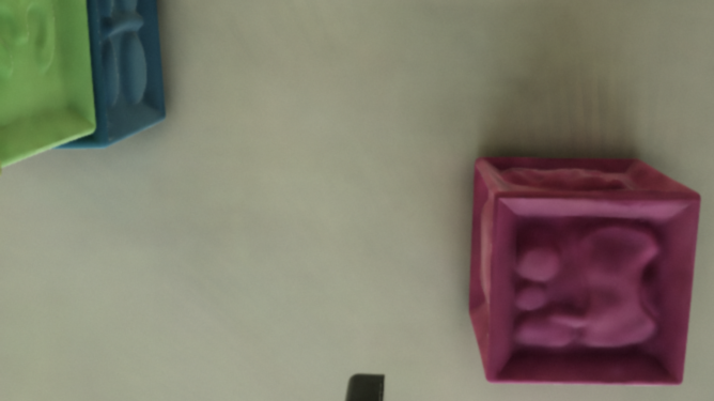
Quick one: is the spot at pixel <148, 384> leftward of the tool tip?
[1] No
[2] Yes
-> 2
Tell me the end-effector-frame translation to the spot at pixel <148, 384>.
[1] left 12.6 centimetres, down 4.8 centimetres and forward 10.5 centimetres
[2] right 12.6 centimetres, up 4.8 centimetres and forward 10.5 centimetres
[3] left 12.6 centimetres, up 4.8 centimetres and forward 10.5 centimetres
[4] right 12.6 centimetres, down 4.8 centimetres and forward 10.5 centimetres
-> 1
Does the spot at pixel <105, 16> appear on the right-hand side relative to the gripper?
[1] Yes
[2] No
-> 2
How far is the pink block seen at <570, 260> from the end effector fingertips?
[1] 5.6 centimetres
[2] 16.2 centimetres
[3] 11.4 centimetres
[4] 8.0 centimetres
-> 1
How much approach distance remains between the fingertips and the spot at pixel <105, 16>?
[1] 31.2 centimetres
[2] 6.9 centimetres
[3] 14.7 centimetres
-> 2
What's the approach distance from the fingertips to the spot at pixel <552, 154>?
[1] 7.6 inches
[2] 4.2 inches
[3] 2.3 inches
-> 2
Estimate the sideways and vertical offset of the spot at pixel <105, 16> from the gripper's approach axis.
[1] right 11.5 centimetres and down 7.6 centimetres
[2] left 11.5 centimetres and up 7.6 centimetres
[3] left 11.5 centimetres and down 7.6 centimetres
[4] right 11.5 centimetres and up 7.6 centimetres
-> 2
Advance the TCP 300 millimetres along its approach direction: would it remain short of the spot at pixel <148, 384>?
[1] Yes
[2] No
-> 2
